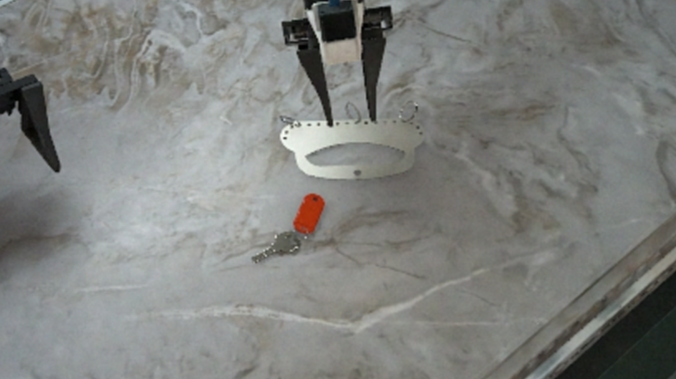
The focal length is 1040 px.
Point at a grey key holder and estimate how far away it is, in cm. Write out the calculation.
Position in the image: (322, 136)
Endpoints: (294, 155), (425, 134)
Span in the image = √((425 − 294)² + (155 − 134)²) = 133 px
True span ≈ 13.9 cm
Distance from the camera = focal length × true span / span in the image = 1040 × 13.9 / 133 = 108.7 cm
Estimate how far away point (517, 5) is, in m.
1.221
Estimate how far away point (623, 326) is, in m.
1.045
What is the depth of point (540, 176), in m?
1.064
